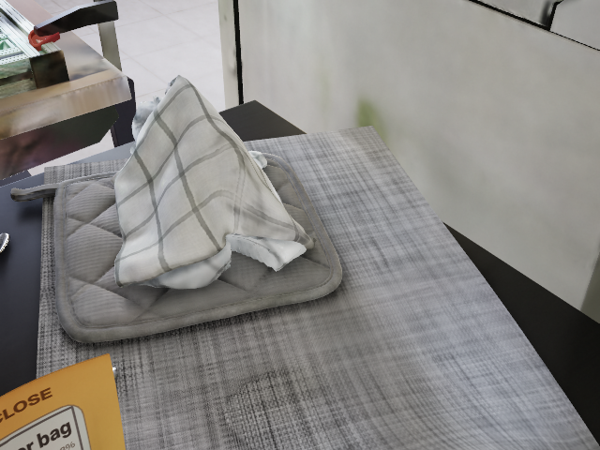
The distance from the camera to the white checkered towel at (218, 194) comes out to 19.8 inches.
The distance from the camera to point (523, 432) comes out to 16.6 inches.
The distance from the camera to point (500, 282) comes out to 21.2 inches.
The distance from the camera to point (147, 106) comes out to 23.0 inches.
